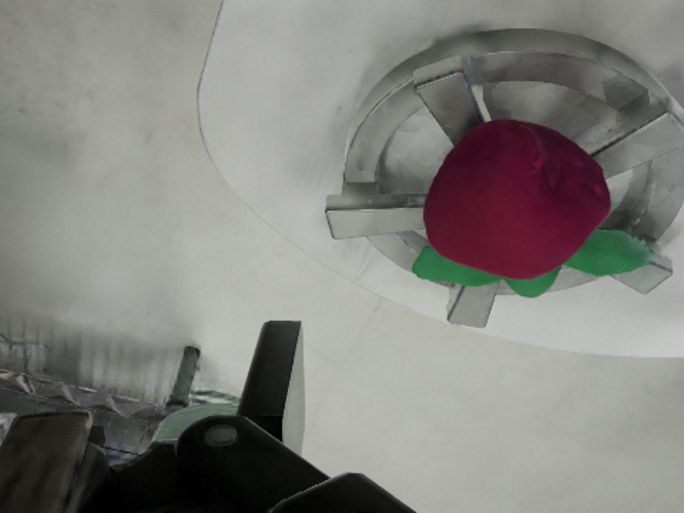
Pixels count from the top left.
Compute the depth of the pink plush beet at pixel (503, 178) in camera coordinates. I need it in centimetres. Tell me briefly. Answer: I'd estimate 24.7 centimeters.
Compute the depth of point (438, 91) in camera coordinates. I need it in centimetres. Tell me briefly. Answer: I'd estimate 28.2 centimeters.
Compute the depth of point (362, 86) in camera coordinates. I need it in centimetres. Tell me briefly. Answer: I'd estimate 31.7 centimeters.
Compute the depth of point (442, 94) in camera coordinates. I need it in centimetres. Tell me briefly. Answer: I'd estimate 28.3 centimeters.
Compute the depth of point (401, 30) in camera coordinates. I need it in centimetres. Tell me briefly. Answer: I'd estimate 29.7 centimeters.
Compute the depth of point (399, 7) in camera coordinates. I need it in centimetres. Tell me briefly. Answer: I'd estimate 29.1 centimeters.
